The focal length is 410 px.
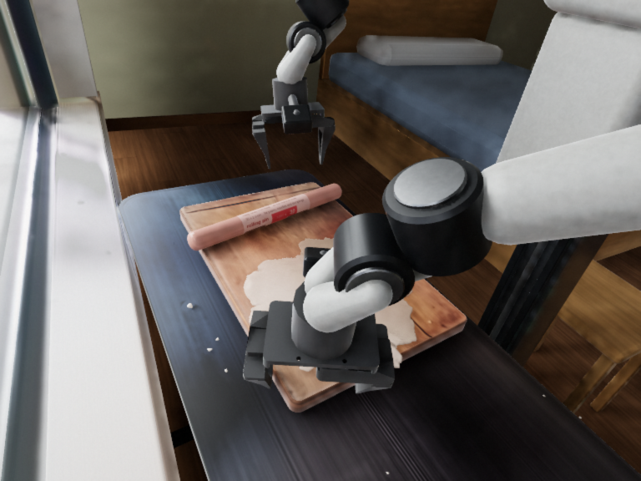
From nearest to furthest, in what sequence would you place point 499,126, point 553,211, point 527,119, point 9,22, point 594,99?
point 553,211
point 594,99
point 527,119
point 9,22
point 499,126

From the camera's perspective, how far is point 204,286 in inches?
22.11

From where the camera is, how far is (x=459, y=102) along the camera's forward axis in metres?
2.12

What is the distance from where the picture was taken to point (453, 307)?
549mm

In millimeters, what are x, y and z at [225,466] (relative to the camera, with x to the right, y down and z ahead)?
(-88, 209, 375)

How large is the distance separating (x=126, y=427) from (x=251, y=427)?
4.77 inches

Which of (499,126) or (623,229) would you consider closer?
(623,229)

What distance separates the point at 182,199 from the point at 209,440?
1.501ft

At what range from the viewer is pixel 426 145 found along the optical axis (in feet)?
6.94

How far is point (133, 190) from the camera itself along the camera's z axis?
2024 mm

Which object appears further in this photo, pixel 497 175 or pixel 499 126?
pixel 499 126

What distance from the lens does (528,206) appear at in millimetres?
232

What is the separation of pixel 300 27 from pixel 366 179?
181.4 centimetres

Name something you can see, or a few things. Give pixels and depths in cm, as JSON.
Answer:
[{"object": "pink rolling pin", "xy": [334, 193], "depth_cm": 72.5}]

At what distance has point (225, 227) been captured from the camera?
598 mm

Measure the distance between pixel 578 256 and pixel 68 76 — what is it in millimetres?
1276

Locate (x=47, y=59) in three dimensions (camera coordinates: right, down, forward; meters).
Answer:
(-0.682, -0.452, 1.014)

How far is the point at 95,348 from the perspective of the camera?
46.5 cm
